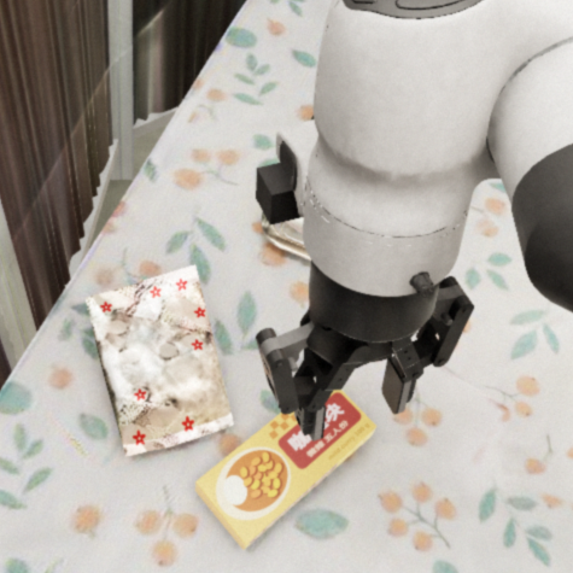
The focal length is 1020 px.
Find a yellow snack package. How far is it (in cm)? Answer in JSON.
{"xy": [272, 486], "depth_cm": 84.6}
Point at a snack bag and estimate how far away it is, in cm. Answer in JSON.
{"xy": [158, 361], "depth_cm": 89.0}
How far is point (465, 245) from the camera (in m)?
1.03
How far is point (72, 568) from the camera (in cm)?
81.4
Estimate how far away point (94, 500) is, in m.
0.85
